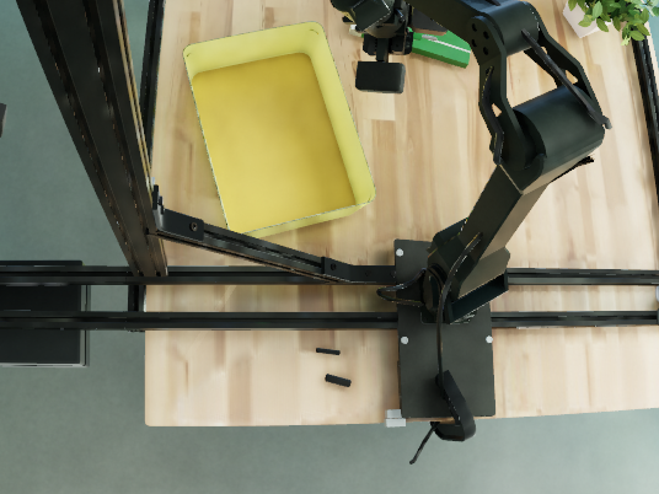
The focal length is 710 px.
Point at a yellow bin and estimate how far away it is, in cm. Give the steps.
Pixel: (263, 189)
Edge pixels: (205, 146), (350, 108)
Apparent span = sqrt((350 - 205)^2 + (146 - 108)^2) = 150 px
Actual span ≈ 18.6 cm
Distance from the camera = focal length * actual span / apparent span = 710 * 18.6 / 150 = 88.0 cm
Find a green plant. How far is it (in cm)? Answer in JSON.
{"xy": [584, 1], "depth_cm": 89.7}
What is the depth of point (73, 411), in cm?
150.4
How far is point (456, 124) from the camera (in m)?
0.938
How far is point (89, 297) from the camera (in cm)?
86.1
